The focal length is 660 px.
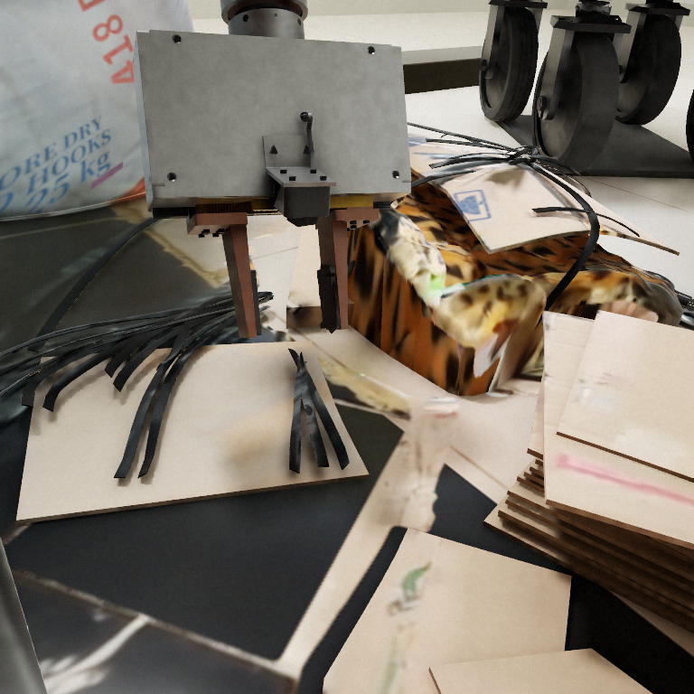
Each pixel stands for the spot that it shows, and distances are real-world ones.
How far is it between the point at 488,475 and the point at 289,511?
0.13 meters

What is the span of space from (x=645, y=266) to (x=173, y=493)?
0.56 m

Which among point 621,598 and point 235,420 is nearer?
point 621,598

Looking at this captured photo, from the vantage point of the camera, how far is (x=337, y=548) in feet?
1.19

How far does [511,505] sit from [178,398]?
0.23m

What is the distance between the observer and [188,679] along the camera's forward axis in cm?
29.6

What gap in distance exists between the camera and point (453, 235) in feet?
1.76

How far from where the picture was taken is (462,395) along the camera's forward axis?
0.49 metres

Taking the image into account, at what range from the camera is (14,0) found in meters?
0.58

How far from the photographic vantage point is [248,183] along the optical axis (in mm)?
346

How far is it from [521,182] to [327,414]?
252 millimetres

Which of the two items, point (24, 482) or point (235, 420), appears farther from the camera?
point (235, 420)

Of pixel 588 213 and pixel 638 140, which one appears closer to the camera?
pixel 588 213

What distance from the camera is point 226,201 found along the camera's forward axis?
35.6cm

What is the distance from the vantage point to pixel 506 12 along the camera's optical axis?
1.12 meters

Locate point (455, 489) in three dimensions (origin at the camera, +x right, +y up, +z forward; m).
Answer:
(0.067, -0.088, 0.407)

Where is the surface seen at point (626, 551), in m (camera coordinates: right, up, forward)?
(0.146, -0.107, 0.346)

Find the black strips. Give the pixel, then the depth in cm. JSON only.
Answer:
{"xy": [183, 315], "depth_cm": 53.3}
